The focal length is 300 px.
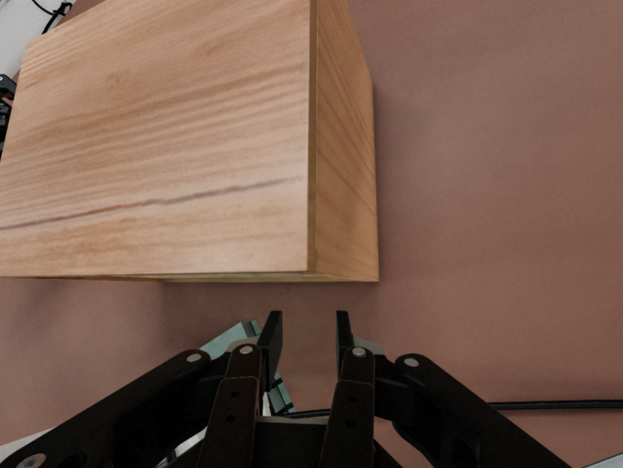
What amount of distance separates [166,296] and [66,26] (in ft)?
1.139

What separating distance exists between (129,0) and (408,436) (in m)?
0.375

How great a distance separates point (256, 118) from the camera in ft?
0.601

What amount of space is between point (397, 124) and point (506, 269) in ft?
0.669

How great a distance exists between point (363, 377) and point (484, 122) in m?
0.332

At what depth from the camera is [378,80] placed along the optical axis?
0.385 meters

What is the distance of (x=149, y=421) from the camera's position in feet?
0.306

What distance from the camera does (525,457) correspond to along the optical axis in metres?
0.070

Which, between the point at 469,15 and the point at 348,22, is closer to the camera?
the point at 348,22

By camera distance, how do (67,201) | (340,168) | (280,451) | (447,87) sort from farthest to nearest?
1. (447,87)
2. (67,201)
3. (340,168)
4. (280,451)

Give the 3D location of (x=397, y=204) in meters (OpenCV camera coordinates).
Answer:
(0.101, -0.035, 0.348)

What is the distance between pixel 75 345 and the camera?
1.717ft

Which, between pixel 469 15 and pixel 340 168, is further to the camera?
pixel 469 15

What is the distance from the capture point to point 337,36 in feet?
0.778

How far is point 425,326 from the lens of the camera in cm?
31.5

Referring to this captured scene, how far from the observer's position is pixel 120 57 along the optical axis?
25.3 centimetres

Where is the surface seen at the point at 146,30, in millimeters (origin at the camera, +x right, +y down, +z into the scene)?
(-136, -167, 244)
